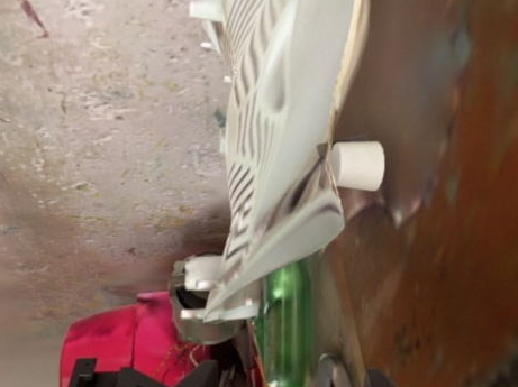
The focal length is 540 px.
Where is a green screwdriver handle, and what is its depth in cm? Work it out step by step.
Location: (283, 339)
Edge pixels: (264, 325), (310, 325)
Size in pixels = 310 - 264 = 46 px
Real size ≈ 3.1 cm
Depth = focal length · real size / size in pixels = 540 · 3.1 / 46 = 36.4 cm
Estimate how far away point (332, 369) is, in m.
0.30
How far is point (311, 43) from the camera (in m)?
0.25
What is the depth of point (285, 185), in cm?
23.8
